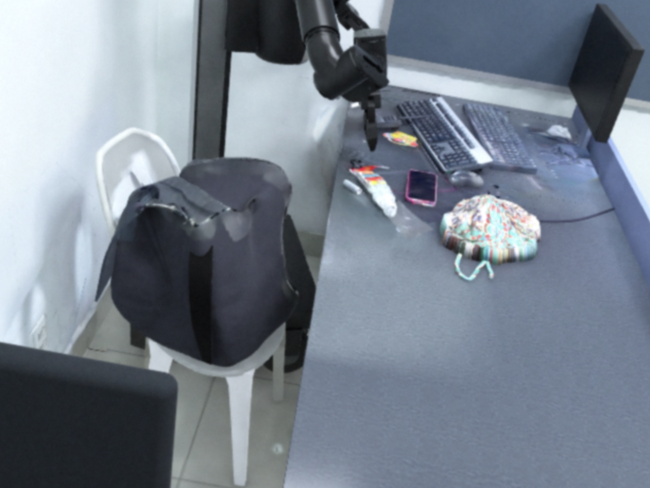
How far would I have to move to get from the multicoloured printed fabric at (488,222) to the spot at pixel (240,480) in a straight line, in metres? The actual distance between the multicoloured printed fabric at (488,222) and the spot at pixel (240,480) is close to 1.00 m.
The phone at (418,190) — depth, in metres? In this image, the depth of the phone at (418,190) is roughly 1.91 m.
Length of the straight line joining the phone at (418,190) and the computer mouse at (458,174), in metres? The phone at (418,190) and the computer mouse at (458,174) are 0.15 m apart.
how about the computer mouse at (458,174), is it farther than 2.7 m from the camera no
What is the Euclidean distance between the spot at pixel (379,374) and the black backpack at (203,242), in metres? From the spot at pixel (379,374) to the black backpack at (203,242) it is 0.50 m.
